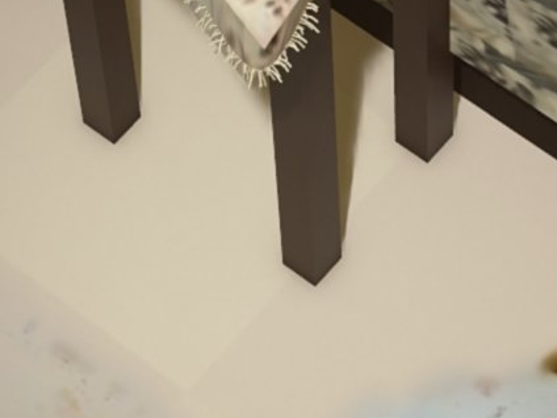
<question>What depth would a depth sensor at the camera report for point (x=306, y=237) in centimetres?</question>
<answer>about 292 centimeters</answer>
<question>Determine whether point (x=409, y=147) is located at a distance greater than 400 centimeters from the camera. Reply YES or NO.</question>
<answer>NO</answer>
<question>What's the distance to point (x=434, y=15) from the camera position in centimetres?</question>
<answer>about 285 centimeters</answer>
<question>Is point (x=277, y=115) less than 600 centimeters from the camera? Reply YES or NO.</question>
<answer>YES</answer>
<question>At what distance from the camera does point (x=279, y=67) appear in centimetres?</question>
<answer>about 271 centimeters</answer>
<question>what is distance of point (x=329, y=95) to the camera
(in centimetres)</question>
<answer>about 276 centimeters</answer>
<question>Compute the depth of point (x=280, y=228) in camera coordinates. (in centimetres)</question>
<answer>about 295 centimeters</answer>
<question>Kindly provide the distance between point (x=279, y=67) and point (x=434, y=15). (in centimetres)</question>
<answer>about 19 centimeters</answer>
